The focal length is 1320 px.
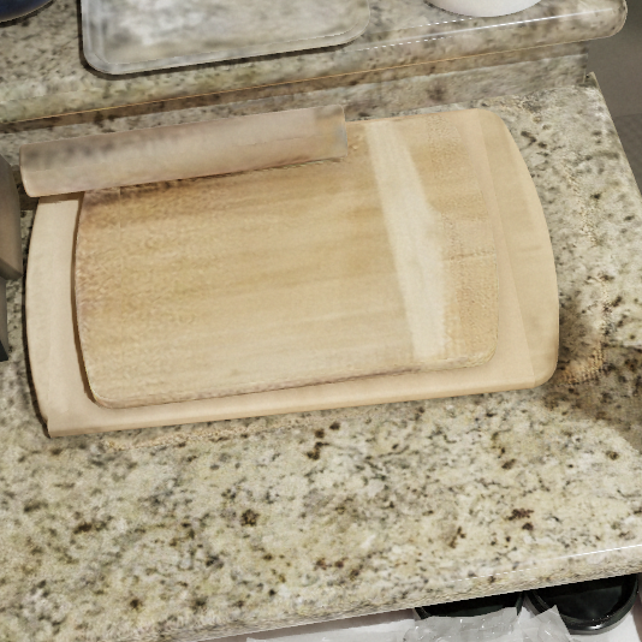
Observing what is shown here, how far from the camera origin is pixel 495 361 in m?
1.085

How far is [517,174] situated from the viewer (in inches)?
47.67

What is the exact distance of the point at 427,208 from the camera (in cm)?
116.8

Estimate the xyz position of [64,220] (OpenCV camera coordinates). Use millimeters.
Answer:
(-234, -90, 1209)

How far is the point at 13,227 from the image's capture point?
118.2 cm

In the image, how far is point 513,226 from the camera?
1173 millimetres

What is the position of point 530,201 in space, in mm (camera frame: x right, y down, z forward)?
(187, -105, 1190)

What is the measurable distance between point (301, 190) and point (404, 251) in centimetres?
11.7

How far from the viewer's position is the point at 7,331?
1150 millimetres

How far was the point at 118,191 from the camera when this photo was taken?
120.2 cm

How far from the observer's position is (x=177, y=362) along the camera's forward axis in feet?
3.544

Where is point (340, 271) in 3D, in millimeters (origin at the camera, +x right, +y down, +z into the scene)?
(17, -42, 1130)

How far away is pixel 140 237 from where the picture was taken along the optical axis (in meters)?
1.166
